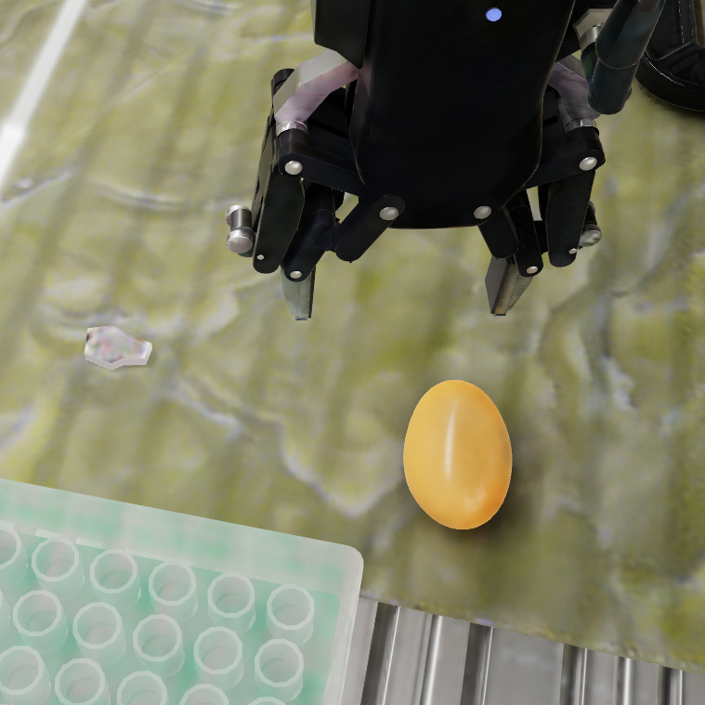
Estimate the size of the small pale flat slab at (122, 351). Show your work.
Physical size ≈ 3.1 cm
Endpoints: (86, 337), (146, 361)
Size in pixels = √((146 - 86)² + (361 - 337)²) = 65 px
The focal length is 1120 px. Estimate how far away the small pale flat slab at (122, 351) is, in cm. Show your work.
Depth = focal length · physical size / size in pixels = 1120 · 3.1 / 65 = 53.4 cm
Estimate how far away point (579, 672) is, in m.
0.478
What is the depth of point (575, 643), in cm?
47.3
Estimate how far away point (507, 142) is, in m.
0.357
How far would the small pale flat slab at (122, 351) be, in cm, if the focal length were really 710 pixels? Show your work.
Depth = focal length · physical size / size in pixels = 710 · 3.1 / 65 = 33.9 cm
